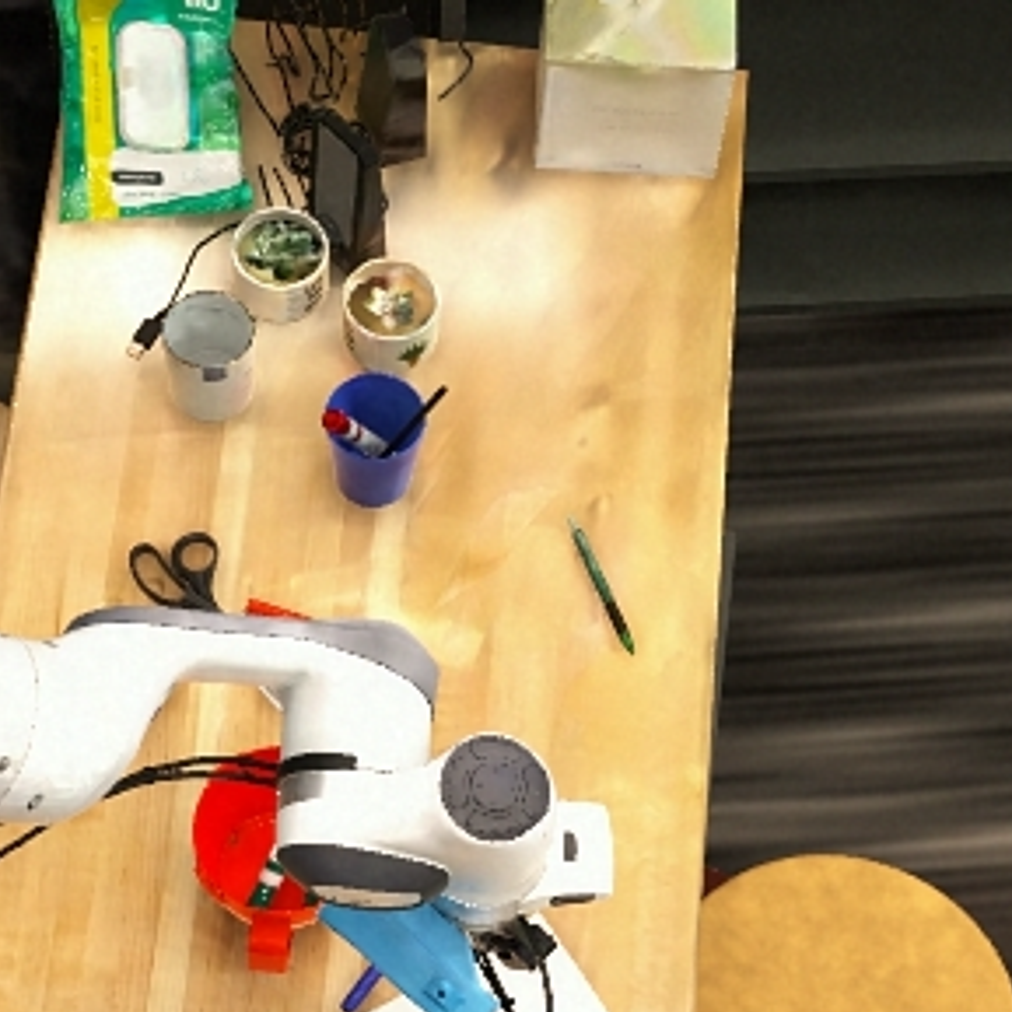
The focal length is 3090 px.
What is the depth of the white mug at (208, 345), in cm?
252.8
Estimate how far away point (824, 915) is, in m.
2.759
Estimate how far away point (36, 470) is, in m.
2.523
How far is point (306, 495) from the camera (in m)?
2.530
